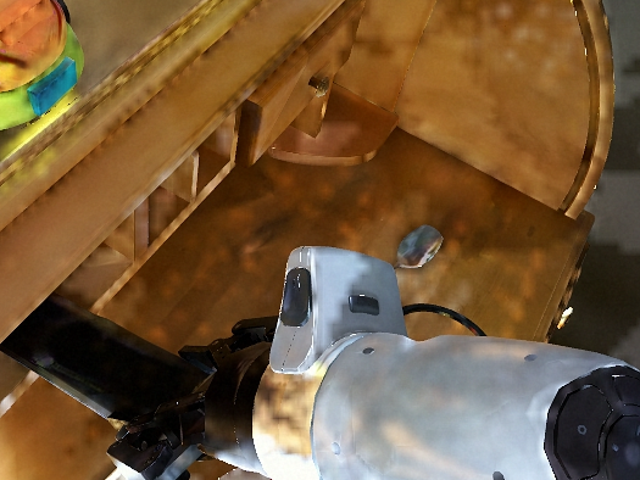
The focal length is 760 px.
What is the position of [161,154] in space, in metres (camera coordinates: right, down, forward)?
(-0.091, -0.049, 0.436)

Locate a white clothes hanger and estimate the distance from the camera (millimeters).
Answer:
(116, 475), 678 millimeters

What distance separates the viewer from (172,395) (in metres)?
0.52

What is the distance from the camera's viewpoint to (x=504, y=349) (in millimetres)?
299

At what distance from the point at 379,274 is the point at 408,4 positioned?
576mm

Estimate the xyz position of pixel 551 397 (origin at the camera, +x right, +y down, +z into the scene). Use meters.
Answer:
(0.083, 0.057, 0.269)

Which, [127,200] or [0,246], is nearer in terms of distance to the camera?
[0,246]

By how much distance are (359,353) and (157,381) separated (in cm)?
22.4

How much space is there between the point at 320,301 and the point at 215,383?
9.1cm

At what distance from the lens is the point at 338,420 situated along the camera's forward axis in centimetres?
33.3

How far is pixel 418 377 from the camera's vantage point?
12.13 inches

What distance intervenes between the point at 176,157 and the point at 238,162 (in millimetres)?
293

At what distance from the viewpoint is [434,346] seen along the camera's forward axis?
322 millimetres

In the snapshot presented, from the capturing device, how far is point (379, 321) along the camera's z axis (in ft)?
1.30

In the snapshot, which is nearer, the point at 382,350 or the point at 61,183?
the point at 382,350

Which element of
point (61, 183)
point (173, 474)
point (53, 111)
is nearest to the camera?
point (53, 111)

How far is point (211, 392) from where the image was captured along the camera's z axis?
0.42 metres

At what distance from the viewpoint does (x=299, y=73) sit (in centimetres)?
71.5
